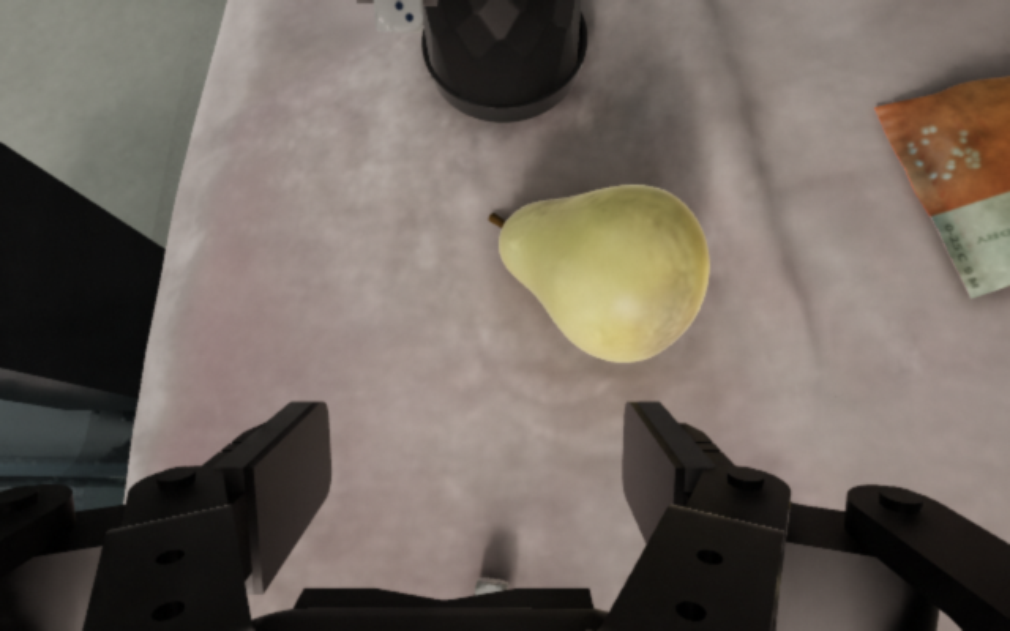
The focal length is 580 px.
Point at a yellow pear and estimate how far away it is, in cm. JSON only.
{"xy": [625, 267], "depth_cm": 20.1}
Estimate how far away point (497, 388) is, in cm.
25.2
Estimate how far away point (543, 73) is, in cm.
26.5
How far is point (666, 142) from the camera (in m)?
0.284
